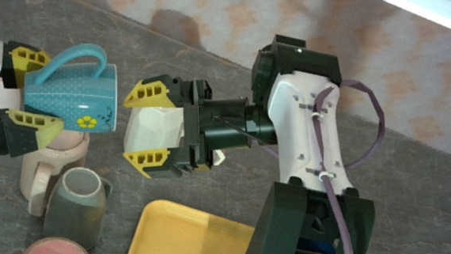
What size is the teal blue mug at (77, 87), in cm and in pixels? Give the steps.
Real span ≈ 10.3 cm
Endpoints: (24, 87), (116, 87)
Span in the image = 116 − 24 = 92 px
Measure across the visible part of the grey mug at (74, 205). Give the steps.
Real span ≈ 7.7 cm
Endpoints: (49, 199), (105, 213)
Span in the image = √((105 − 49)² + (213 − 199)²) = 58 px
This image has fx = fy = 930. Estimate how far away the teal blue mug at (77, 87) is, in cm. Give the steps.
Distance = focal length × real span ÷ span in the image = 930 × 10.3 ÷ 92 = 104.1 cm
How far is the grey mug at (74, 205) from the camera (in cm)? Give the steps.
Distance = focal length × real span ÷ span in the image = 930 × 7.7 ÷ 58 = 123.5 cm
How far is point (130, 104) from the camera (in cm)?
106.8
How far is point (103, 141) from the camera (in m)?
1.429
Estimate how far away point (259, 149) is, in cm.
149.0
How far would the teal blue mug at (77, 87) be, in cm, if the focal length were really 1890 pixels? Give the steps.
Distance = focal length × real span ÷ span in the image = 1890 × 10.3 ÷ 92 = 211.6 cm
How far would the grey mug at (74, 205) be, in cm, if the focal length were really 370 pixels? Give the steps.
Distance = focal length × real span ÷ span in the image = 370 × 7.7 ÷ 58 = 49.1 cm
